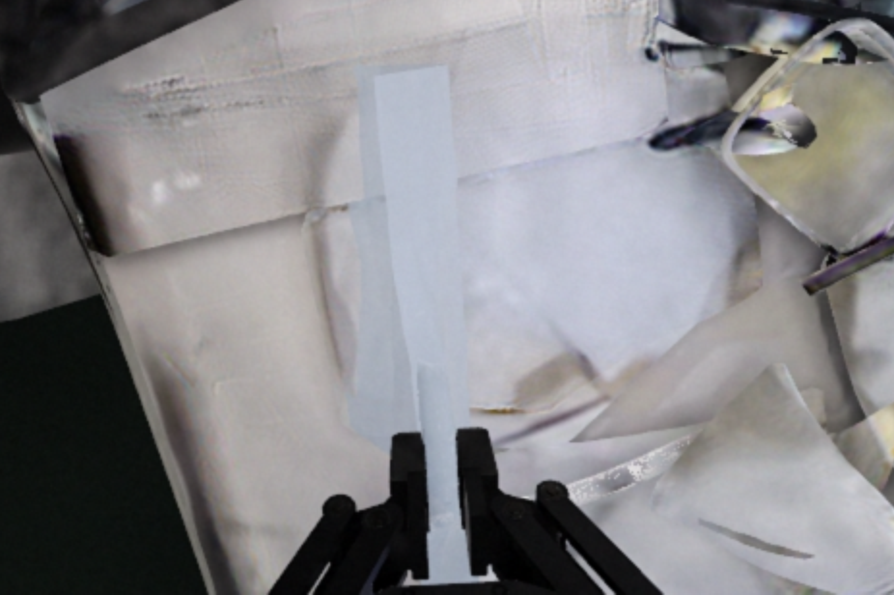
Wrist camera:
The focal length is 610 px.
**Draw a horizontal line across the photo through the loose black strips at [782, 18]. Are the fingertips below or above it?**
Below

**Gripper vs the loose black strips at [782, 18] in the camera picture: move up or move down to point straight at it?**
Up

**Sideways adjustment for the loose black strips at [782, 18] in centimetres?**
16.0 cm to the right

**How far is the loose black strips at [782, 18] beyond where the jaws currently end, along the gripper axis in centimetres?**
14.9 cm

